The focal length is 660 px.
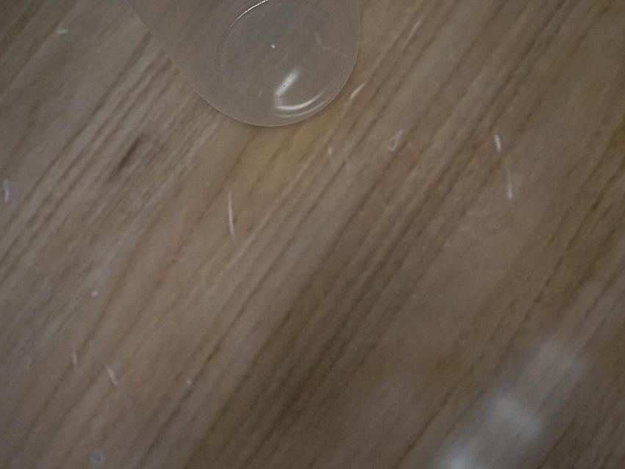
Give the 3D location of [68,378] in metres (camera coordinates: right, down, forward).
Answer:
(-0.086, 0.051, 0.232)

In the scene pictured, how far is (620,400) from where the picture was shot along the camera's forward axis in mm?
202

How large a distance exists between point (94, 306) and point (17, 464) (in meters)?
0.059

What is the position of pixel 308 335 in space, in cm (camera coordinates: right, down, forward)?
(-0.1, 3.4, 22.2)

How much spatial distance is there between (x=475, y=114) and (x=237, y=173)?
8.7 cm

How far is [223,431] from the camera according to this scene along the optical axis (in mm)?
220

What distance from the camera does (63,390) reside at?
0.760ft

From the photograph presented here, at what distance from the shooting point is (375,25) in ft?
0.792

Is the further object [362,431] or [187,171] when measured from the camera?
[187,171]

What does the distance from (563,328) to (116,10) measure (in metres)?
0.204

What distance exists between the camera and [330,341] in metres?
0.220

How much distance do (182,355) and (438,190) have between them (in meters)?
0.105

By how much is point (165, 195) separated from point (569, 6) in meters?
0.160

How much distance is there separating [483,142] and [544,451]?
0.103m

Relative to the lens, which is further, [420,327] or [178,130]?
[178,130]

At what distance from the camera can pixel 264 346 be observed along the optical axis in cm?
22.3

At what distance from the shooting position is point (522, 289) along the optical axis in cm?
21.4

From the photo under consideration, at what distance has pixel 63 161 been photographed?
250 millimetres

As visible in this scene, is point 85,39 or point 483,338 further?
point 85,39

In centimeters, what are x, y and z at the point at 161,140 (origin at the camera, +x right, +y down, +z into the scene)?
(-5.6, -3.5, 24.6)

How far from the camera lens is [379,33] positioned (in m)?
0.241
